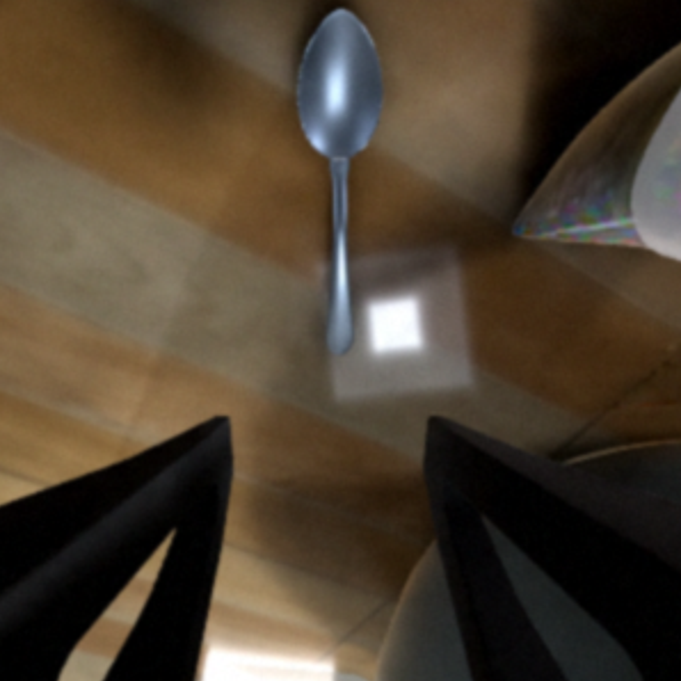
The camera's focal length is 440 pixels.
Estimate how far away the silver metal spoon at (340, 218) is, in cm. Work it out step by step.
Physical size ≈ 13.5 cm
Edge pixels: (340, 9), (340, 356)
Size in the image = 356 - 9 = 347 px
Distance from the camera = focal length * physical size / size in the image = 440 * 13.5 / 347 = 17.1 cm
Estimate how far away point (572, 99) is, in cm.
16.3
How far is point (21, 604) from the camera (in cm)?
3.1
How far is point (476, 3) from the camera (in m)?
0.15
